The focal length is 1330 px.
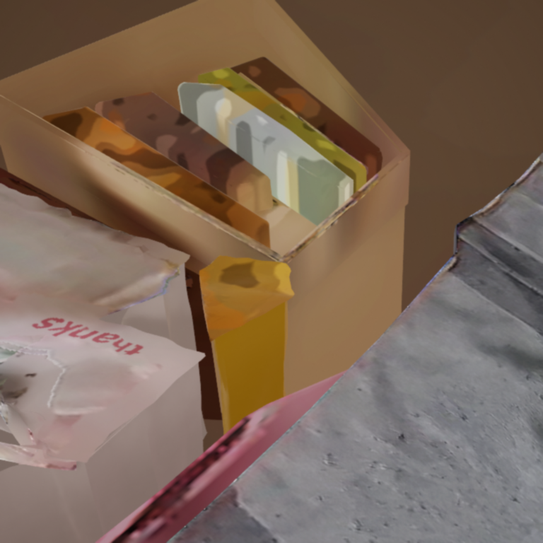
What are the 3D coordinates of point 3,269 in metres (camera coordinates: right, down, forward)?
(-0.261, -0.002, 1.295)

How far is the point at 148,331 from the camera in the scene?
1.273 metres

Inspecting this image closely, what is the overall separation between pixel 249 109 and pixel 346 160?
0.387ft

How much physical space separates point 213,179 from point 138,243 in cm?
10.2

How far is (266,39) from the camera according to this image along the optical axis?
5.024ft

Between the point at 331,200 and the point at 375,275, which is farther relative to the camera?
the point at 375,275

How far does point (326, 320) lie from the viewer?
4.499 feet

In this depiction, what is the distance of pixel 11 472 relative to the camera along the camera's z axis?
1.160 metres

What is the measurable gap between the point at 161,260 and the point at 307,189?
0.161 meters

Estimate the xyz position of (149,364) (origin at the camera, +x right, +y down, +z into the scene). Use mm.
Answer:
(-105, 80, 1141)

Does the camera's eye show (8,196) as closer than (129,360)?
No

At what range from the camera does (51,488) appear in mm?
1169

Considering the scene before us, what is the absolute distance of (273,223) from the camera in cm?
135.3

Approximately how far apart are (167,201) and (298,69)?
274 mm

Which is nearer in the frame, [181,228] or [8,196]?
[181,228]

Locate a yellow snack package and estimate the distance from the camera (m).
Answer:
[256,350], 1.179 m

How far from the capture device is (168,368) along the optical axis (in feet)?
3.719

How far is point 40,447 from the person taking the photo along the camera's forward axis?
1.099 metres
